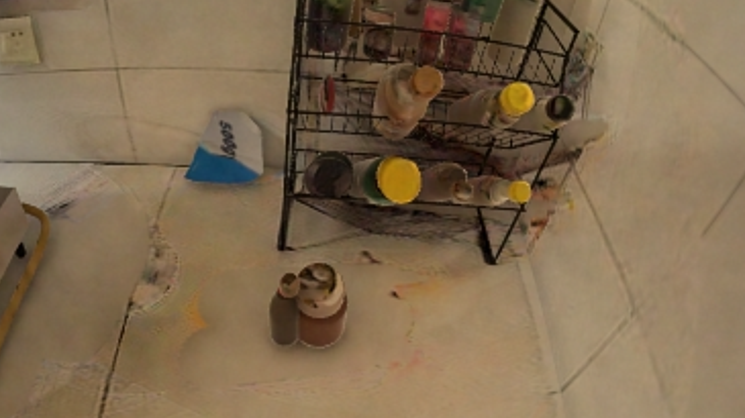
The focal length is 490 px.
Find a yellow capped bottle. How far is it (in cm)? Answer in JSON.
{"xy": [499, 102], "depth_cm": 51.5}
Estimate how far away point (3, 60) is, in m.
0.641
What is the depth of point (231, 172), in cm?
80.5
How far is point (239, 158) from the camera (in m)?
0.798
